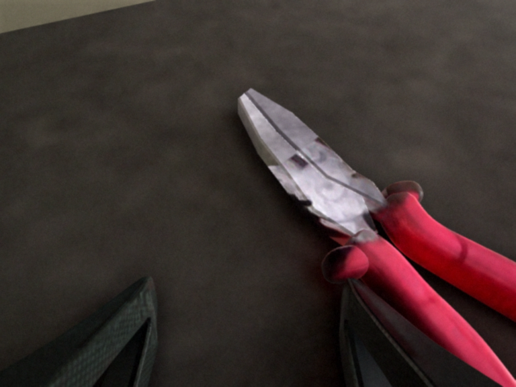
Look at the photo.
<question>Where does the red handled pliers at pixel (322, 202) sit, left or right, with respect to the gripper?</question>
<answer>Right.</answer>
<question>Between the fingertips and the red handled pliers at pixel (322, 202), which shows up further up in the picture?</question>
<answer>The red handled pliers at pixel (322, 202).</answer>
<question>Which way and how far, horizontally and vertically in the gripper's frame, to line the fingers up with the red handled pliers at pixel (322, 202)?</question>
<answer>Right by 2.6 centimetres / up by 2.2 centimetres.</answer>
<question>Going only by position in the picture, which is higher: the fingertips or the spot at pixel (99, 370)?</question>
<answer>The fingertips.</answer>
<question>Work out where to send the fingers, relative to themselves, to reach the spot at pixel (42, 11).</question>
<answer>Left by 12.5 centimetres / up by 8.5 centimetres / forward by 14.2 centimetres.</answer>
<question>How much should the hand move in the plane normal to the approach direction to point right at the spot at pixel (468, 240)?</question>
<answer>Right by 7.2 centimetres / up by 1.5 centimetres.</answer>
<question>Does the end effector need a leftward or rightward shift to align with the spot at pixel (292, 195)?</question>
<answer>Right.</answer>
